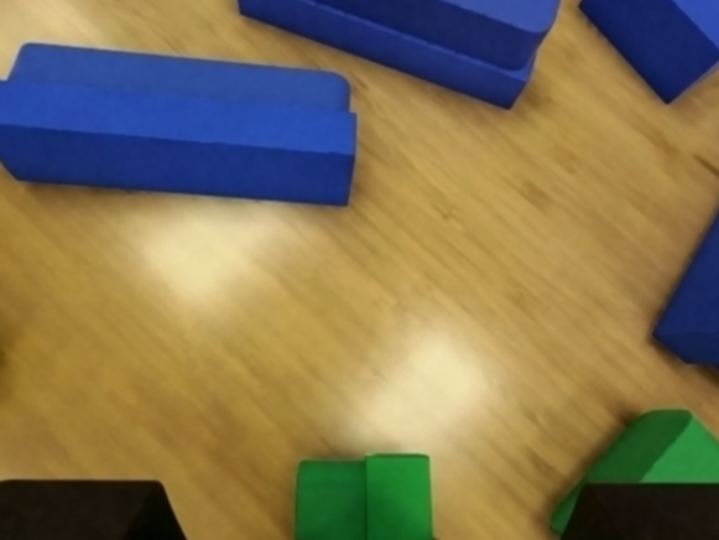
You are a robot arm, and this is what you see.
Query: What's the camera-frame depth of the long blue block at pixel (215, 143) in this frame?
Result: 159mm from the camera.
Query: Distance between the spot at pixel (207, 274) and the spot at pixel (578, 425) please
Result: That's roughly 153mm.
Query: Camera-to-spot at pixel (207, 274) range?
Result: Somewhere near 181mm.
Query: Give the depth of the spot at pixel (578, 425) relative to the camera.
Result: Looks like 179mm.
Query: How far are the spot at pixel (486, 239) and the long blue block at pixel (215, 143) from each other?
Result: I'd say 111mm.
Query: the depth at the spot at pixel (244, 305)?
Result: That's 179mm.
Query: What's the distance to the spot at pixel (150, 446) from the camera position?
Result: It's roughly 160mm from the lens.
